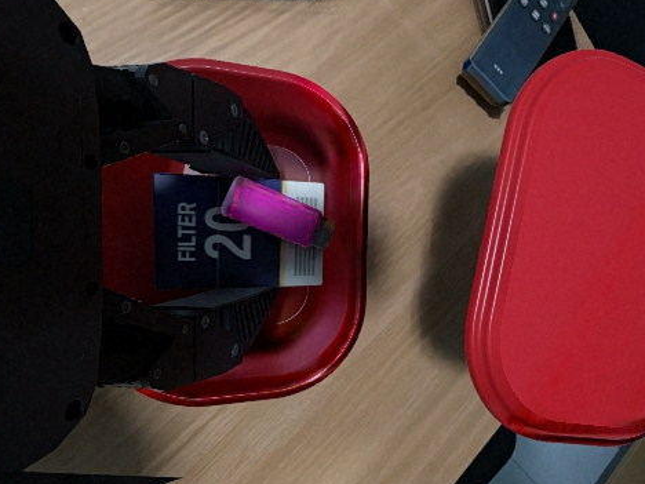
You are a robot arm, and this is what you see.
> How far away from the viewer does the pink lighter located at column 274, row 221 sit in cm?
18.7cm
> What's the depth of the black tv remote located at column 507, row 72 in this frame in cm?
23.0cm
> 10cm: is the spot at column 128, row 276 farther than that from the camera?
Yes
